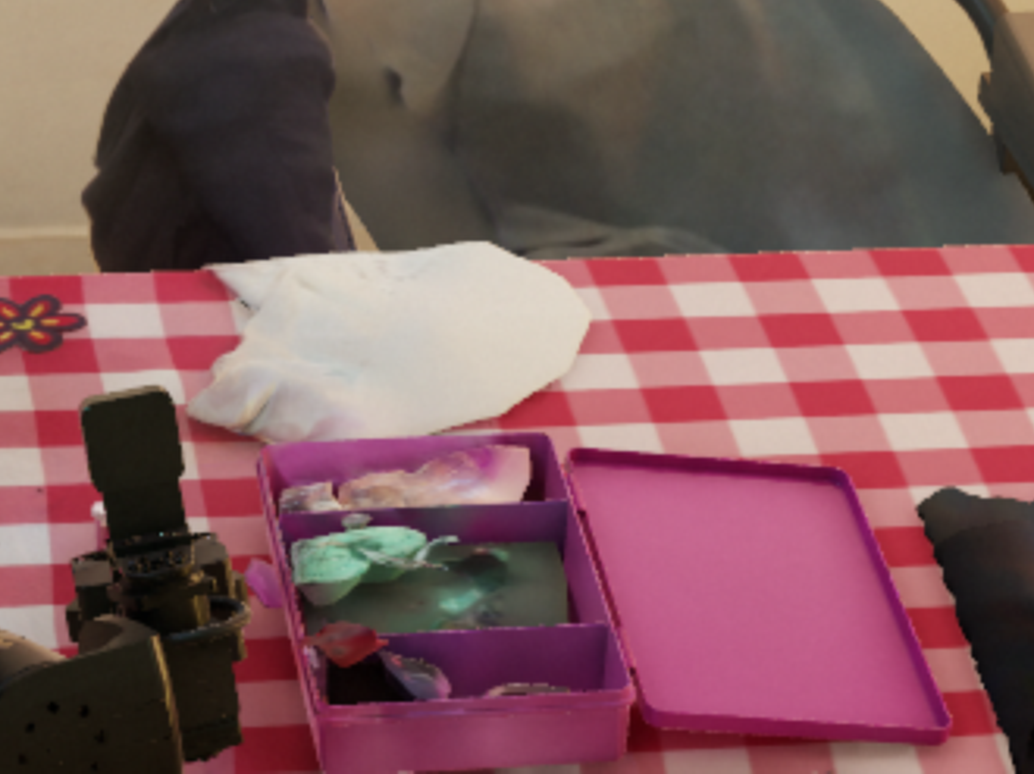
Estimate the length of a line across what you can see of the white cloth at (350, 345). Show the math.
Physical size ≈ 23.2 cm
Endpoints: (222, 355), (588, 327)
Size in pixels = √((588 - 222)² + (355 - 327)²) = 367 px
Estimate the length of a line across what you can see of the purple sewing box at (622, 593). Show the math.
Physical size ≈ 34.9 cm
Endpoints: (285, 611), (892, 579)
Size in pixels = √((892 - 285)² + (611 - 579)²) = 608 px
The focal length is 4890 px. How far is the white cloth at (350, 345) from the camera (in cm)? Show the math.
Depth = focal length × physical size / size in pixels = 4890 × 23.2 / 367 = 309.1 cm
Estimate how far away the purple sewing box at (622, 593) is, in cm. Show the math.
Depth = focal length × physical size / size in pixels = 4890 × 34.9 / 608 = 280.7 cm
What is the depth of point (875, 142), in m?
3.74
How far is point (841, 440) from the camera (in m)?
2.96
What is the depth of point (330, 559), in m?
2.71
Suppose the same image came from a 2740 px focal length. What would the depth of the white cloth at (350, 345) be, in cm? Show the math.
Depth = focal length × physical size / size in pixels = 2740 × 23.2 / 367 = 173.2 cm
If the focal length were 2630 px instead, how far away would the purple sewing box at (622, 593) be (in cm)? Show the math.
Depth = focal length × physical size / size in pixels = 2630 × 34.9 / 608 = 151.0 cm
